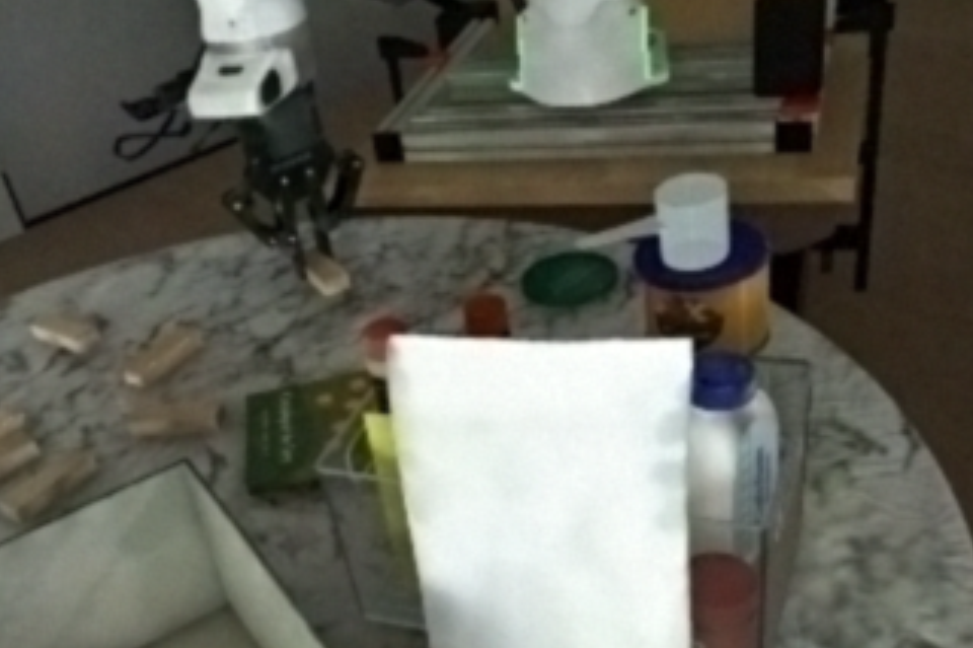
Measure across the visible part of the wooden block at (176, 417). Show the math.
Actual size ≈ 8.0 cm
Edges: (128, 422), (224, 414)
Size in pixels = √((224 - 128)² + (422 - 414)²) = 96 px
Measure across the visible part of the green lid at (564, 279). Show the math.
Actual size ≈ 8.7 cm
Edges: (520, 279), (617, 279)
Size in pixels = 617 - 520 = 97 px
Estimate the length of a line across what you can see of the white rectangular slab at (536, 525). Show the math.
Actual size ≈ 14.4 cm
Edges: (411, 525), (687, 527)
Size in pixels = √((687 - 411)² + (527 - 525)²) = 276 px
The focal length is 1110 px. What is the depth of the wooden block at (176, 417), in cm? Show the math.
Depth = focal length · actual size / size in pixels = 1110 · 8.0 / 96 = 92.5 cm
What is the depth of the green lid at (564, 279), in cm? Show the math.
Depth = focal length · actual size / size in pixels = 1110 · 8.7 / 97 = 99.6 cm
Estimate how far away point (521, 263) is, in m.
1.041
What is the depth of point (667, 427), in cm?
50.0
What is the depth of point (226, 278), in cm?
111.8
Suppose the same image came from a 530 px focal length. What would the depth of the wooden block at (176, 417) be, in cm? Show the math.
Depth = focal length · actual size / size in pixels = 530 · 8.0 / 96 = 44.2 cm
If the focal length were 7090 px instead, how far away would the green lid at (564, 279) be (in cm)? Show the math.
Depth = focal length · actual size / size in pixels = 7090 · 8.7 / 97 = 635.9 cm
